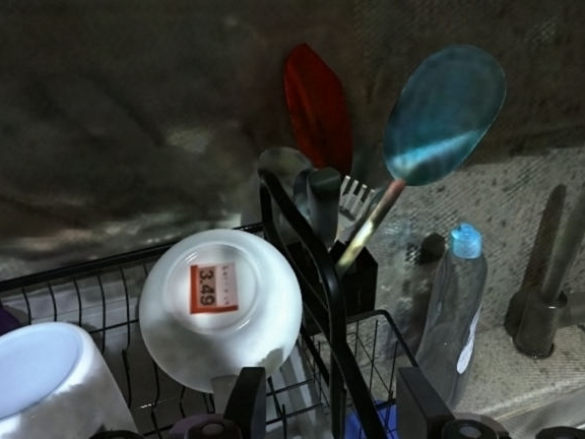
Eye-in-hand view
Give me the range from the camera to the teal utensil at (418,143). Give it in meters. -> 0.328
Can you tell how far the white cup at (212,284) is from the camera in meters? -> 0.274
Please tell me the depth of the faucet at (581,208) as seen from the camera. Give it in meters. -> 0.530
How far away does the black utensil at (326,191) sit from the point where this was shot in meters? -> 0.223
